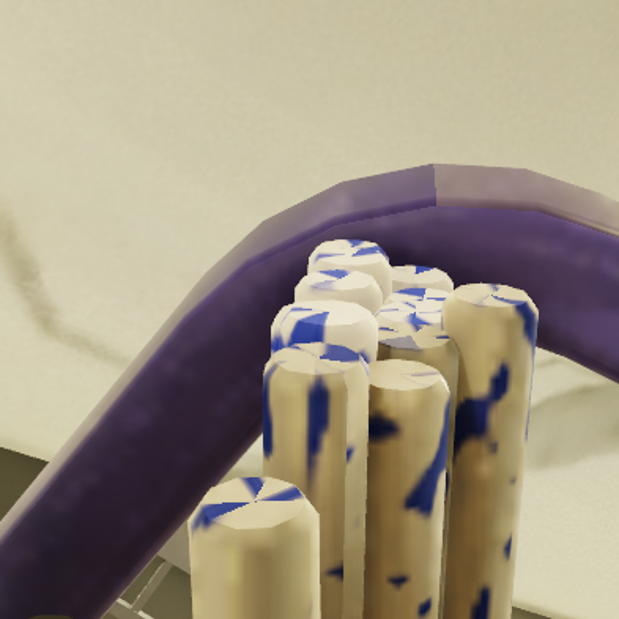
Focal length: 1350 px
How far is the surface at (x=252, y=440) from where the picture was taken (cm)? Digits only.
13.3
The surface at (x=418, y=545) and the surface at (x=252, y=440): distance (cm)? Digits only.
4.2
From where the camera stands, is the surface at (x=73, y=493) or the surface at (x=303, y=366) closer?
surface at (x=303, y=366)
